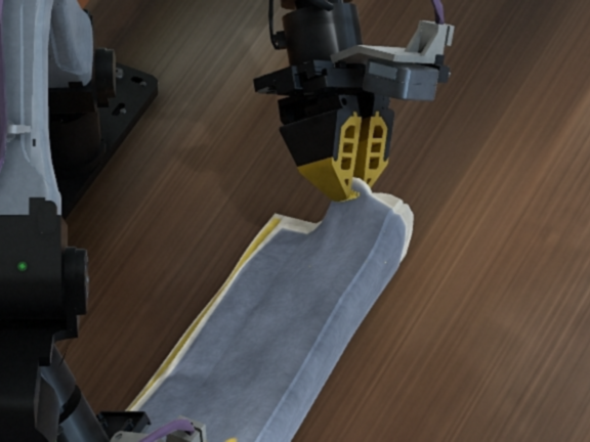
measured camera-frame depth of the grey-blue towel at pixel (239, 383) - 227cm
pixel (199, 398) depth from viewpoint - 228cm
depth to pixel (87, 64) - 232cm
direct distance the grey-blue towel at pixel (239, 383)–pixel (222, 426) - 4cm
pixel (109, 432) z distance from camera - 213cm
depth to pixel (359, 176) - 236cm
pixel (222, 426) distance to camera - 224cm
